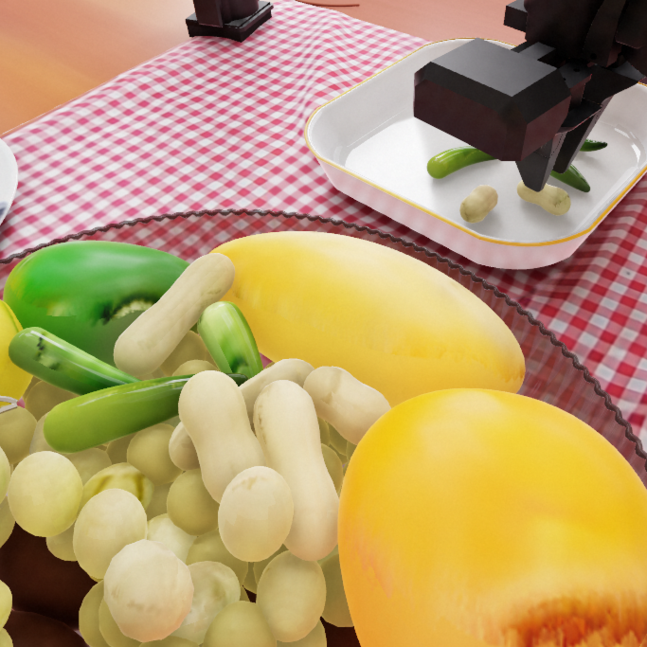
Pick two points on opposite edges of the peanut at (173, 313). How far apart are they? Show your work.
Real size ≈ 1.3 cm
Endpoints: (159, 299), (189, 329)
Apparent size = √((189 − 159)² + (329 − 299)²) = 42 px
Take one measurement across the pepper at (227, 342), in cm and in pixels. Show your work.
Real size ≈ 1.4 cm
Endpoints: (209, 352), (251, 331)
Apparent size = √((251 − 209)² + (352 − 331)²) = 47 px
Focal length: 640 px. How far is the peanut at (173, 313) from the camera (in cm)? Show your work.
Distance = focal length × real size ÷ apparent size = 640 × 1.3 ÷ 42 = 19.8 cm
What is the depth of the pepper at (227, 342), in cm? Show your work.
Distance = focal length × real size ÷ apparent size = 640 × 1.4 ÷ 47 = 19.1 cm
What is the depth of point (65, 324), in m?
0.19
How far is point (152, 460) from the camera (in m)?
0.17
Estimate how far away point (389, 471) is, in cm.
13.0
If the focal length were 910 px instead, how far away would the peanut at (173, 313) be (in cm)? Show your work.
Distance = focal length × real size ÷ apparent size = 910 × 1.3 ÷ 42 = 28.2 cm
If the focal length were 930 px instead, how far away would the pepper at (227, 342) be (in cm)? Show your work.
Distance = focal length × real size ÷ apparent size = 930 × 1.4 ÷ 47 = 27.7 cm
